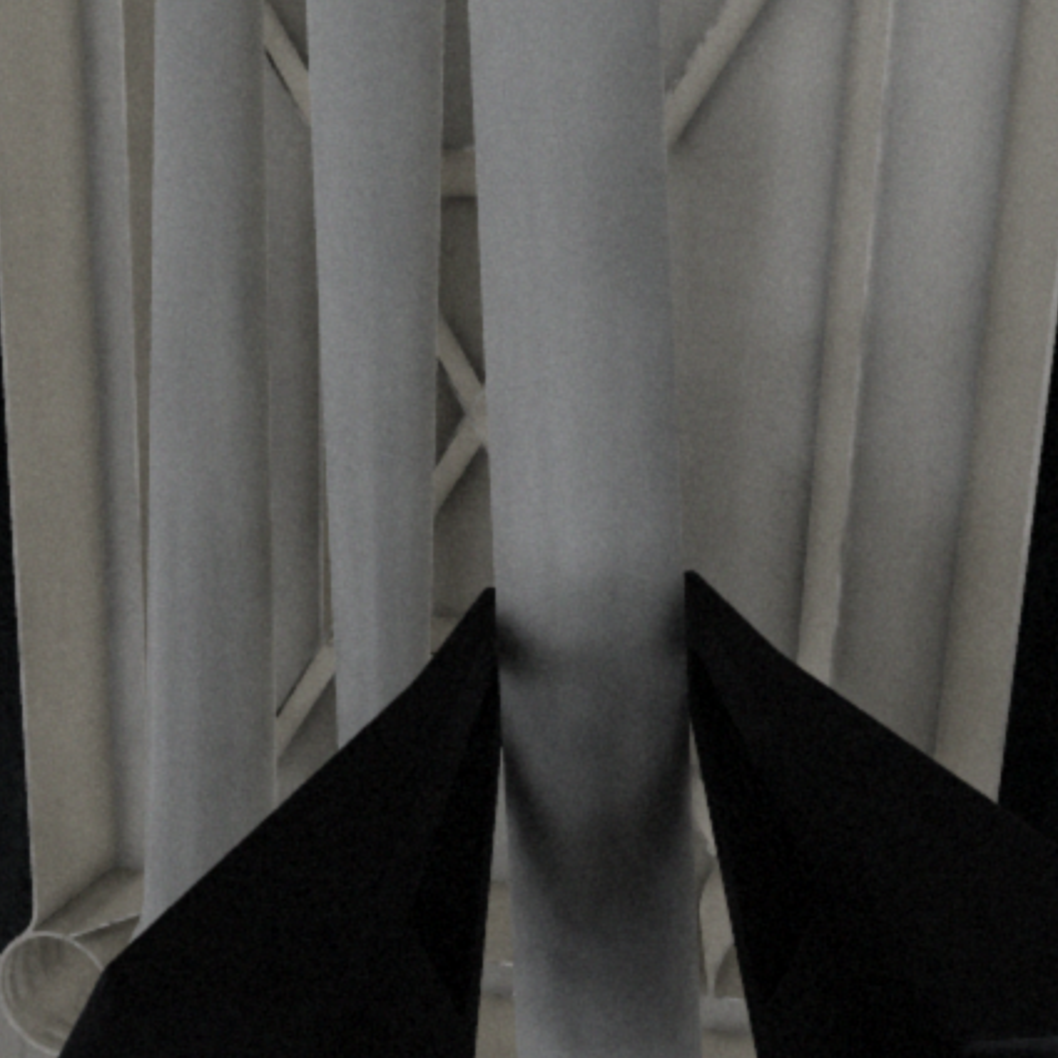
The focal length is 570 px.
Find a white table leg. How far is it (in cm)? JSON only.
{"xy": [591, 247], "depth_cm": 8.3}
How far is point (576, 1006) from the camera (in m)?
0.098
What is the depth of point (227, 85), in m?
0.175
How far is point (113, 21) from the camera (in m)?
0.241
